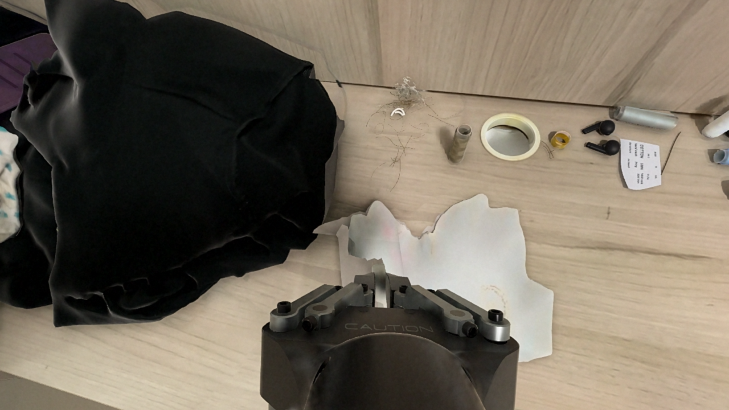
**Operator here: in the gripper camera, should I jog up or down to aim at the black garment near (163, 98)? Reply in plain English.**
To face the black garment near (163, 98) head-on, the arm should shift in its camera frame up.

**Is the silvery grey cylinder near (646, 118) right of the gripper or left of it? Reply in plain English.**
In the photo, the silvery grey cylinder near (646, 118) is found to the right of the gripper.

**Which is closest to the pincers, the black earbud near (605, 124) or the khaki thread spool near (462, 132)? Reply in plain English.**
In the comparison of the black earbud near (605, 124) and the khaki thread spool near (462, 132), the gripper's nearest is the khaki thread spool.

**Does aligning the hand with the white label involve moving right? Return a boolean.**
True

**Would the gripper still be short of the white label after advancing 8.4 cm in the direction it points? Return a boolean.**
True

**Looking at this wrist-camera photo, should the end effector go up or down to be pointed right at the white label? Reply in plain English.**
In the wrist camera image, pointing straight at the white label requires the gripper to move up.

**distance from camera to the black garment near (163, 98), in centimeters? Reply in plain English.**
The photo places the black garment near (163, 98) at a depth of 30.8 cm.

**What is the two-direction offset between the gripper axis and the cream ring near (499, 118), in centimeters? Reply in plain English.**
Pointing the fingers straight at the cream ring near (499, 118) calls for a shift of 16.4 cm right and 15.7 cm up.

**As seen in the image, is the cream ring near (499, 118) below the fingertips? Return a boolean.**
False.

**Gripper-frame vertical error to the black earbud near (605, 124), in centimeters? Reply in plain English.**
The gripper's vertical error to the black earbud near (605, 124), expressed in its own frame, is 14.1 cm up.

